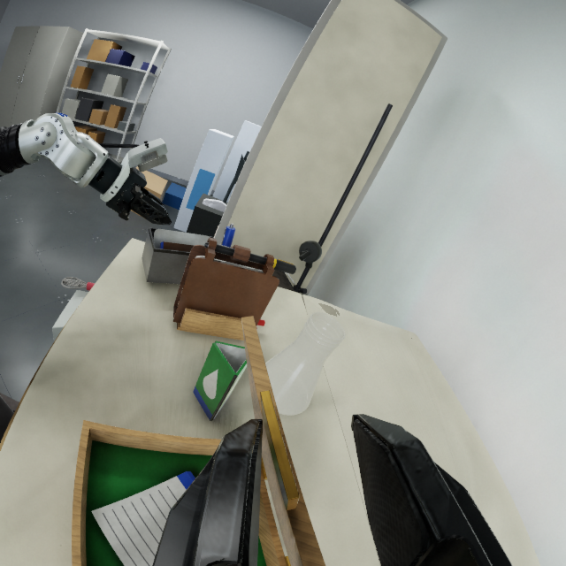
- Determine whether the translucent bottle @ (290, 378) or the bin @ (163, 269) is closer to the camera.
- The translucent bottle is in front.
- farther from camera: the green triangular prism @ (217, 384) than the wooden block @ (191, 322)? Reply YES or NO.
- NO.
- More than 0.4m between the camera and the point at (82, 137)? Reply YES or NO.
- NO.
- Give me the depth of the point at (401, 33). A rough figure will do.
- Roughly 0.60m from the viewpoint.
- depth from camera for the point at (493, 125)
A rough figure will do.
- That's 0.63m.
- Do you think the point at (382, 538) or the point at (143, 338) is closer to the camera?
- The nearer one is the point at (382, 538).
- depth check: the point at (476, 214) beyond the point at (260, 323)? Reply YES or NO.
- YES.
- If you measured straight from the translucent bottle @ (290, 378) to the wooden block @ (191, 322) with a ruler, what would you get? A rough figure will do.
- About 0.16m, straight-line.
